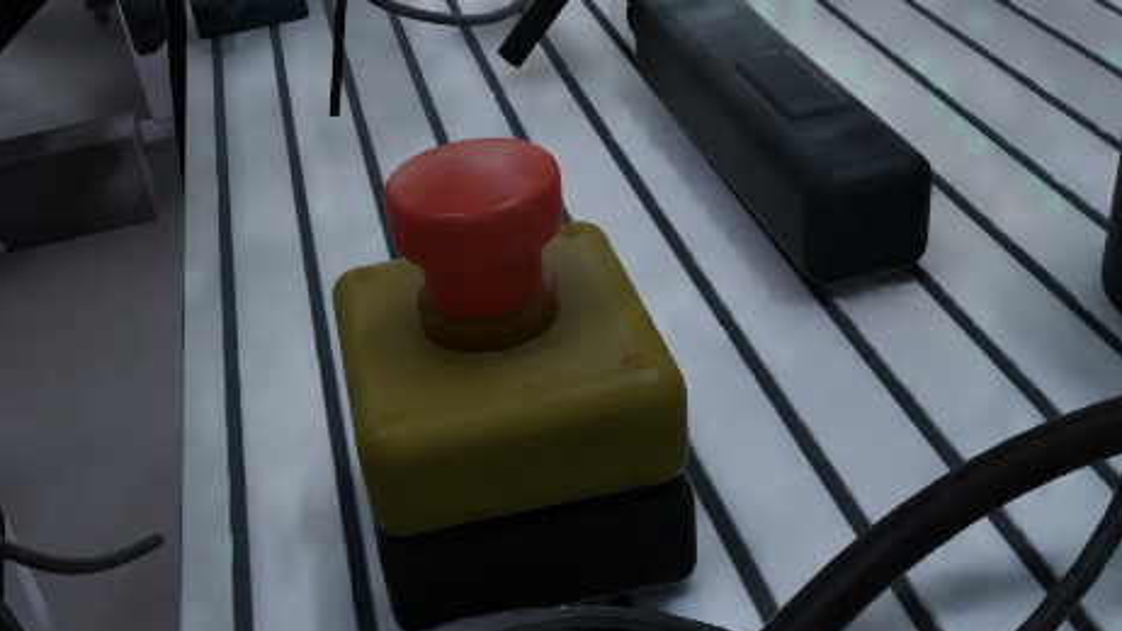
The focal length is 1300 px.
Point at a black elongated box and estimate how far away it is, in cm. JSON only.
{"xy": [737, 95], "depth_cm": 42.1}
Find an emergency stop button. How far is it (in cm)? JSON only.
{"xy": [542, 382], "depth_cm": 27.2}
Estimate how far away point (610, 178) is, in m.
0.470
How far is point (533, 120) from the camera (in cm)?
52.2
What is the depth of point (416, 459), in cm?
26.9
